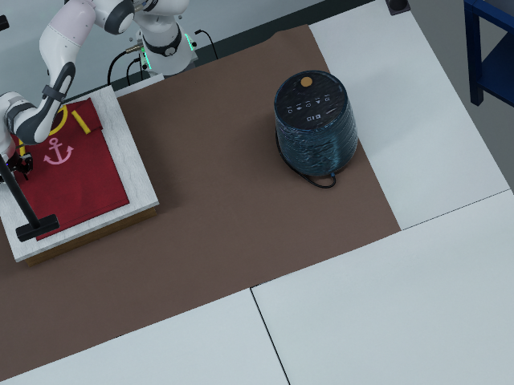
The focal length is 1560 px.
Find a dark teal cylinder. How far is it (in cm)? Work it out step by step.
Location: (331, 139)
Endpoints: (305, 71), (325, 174)
Size in pixels = √((325 - 305)² + (174 - 71)²) = 105 px
Physical size ≈ 31.3 cm
Depth = focal length × physical size / size in pixels = 1560 × 31.3 / 105 = 465.0 cm
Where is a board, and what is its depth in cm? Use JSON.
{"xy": [128, 175], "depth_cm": 461.6}
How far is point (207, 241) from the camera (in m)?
4.59
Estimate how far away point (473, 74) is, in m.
5.38
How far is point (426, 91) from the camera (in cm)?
472.9
